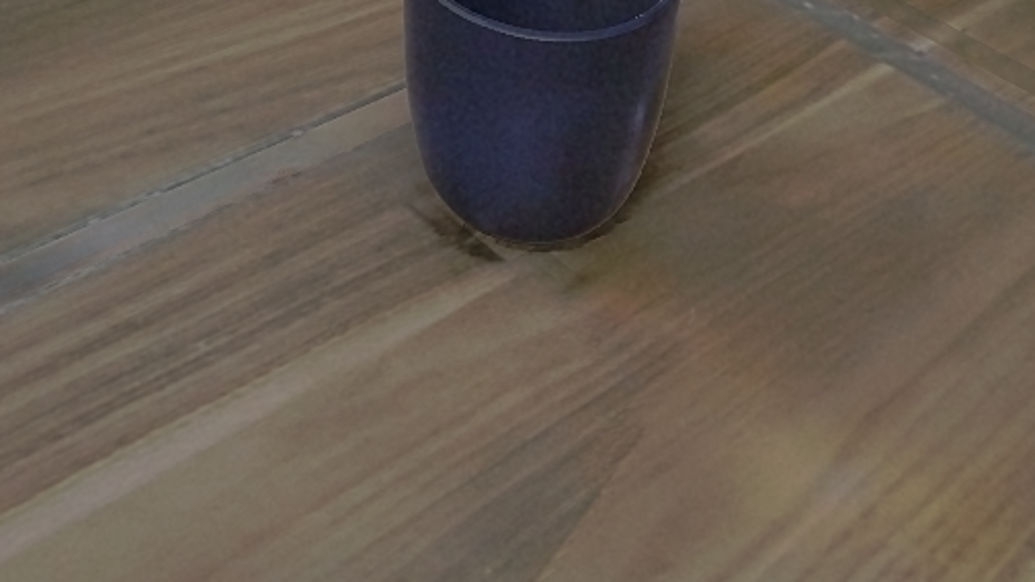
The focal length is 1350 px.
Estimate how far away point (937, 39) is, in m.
0.545
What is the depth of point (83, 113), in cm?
44.8
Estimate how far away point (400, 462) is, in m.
0.349
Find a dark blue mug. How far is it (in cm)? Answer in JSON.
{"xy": [515, 150], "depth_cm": 38.7}
